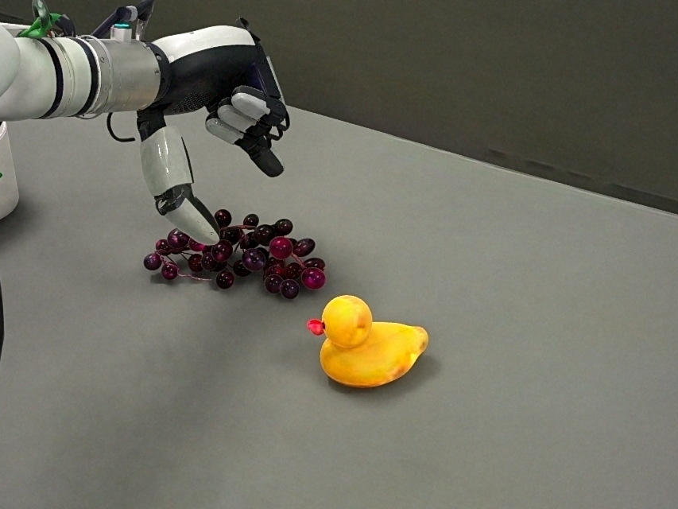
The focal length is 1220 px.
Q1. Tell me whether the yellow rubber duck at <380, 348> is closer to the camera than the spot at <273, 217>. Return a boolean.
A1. True

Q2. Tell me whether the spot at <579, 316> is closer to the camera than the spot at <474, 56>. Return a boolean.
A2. True

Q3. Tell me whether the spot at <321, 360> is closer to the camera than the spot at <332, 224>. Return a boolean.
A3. True

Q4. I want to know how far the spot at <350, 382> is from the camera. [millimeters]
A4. Around 939 millimetres.

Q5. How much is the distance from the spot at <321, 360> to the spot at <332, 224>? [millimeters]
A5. Around 207 millimetres.

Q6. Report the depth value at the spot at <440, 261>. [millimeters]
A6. Around 1068 millimetres.

